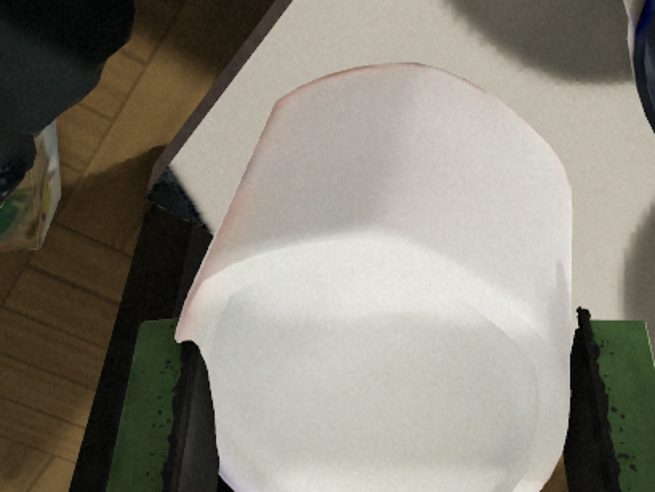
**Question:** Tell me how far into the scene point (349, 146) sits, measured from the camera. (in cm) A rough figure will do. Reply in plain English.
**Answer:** From the viewpoint of this photo, point (349, 146) is 13 cm away.

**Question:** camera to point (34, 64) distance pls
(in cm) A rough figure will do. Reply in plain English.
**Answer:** The camera is separated from point (34, 64) by 47 cm.

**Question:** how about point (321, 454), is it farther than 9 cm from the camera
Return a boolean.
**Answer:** true

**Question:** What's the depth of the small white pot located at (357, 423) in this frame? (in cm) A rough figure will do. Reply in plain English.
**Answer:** In camera coordinates, the small white pot located at (357, 423) has a depth of 14 cm.

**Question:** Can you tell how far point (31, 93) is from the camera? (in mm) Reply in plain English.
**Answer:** The z-distance from the camera to point (31, 93) is 487 mm.

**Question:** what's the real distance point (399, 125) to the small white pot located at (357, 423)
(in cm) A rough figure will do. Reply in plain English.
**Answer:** distance from point (399, 125) to the small white pot located at (357, 423) is roughly 4 cm

